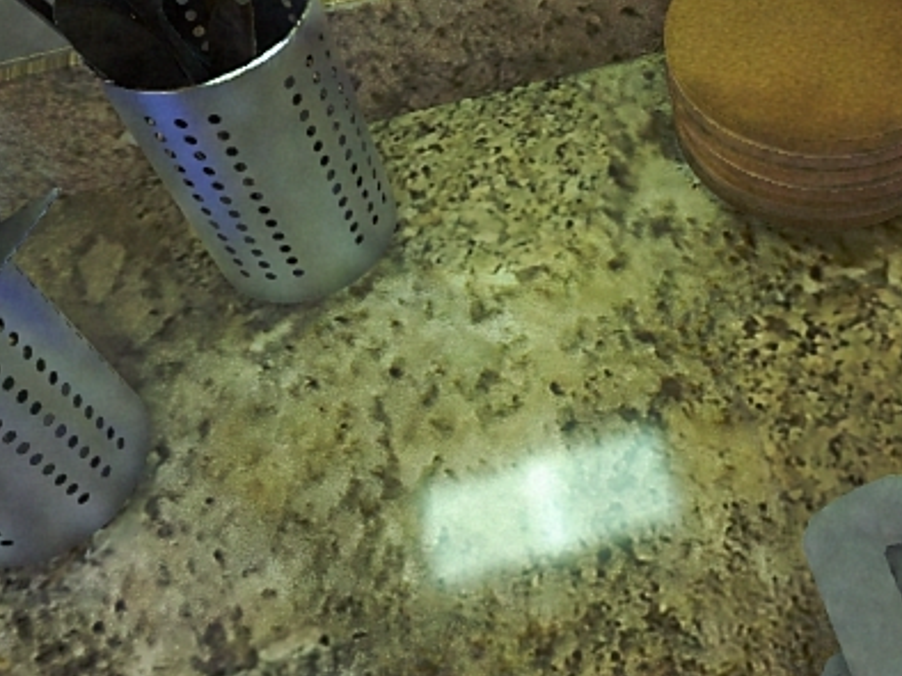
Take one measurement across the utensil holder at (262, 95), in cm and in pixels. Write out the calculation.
Physical size ≈ 11.3 cm
Opposite edges: (169, 193), (347, 74)
Size in the image = sqrt((347 - 169)^2 + (193 - 74)^2) = 214 px
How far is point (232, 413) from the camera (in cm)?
57.9
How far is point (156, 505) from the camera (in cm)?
55.0
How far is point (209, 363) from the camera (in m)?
0.600
